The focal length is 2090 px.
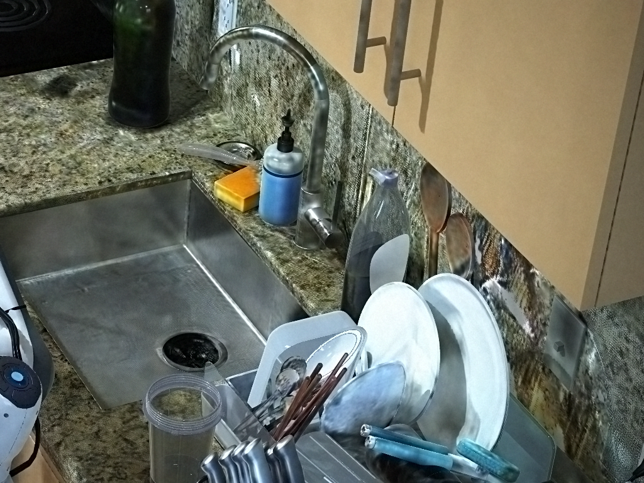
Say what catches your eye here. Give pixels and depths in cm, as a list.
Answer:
- knife [255, 458]: 240.0 cm
- teal utensil [390, 443]: 266.0 cm
- dark green bottle [131, 43]: 346.0 cm

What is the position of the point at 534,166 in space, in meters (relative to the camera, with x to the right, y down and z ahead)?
(0.227, -0.079, 2.223)

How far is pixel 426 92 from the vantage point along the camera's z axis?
239.4 cm

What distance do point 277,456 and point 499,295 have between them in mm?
611

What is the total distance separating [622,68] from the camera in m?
2.05

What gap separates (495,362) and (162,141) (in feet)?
3.27

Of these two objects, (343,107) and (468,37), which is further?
(343,107)

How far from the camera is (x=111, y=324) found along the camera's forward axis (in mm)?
3355

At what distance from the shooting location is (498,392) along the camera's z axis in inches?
106.98

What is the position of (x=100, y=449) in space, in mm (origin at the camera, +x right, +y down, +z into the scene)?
(-302, 285, 2854)

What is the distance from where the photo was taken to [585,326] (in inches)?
107.96

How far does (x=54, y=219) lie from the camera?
3380 millimetres

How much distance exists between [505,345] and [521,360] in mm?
40

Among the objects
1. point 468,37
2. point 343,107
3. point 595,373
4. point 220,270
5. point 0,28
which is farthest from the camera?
point 0,28

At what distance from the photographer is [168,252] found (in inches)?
138.89

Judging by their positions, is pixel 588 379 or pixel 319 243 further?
pixel 319 243

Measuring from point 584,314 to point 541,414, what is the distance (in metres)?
0.21

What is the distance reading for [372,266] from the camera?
3.06m
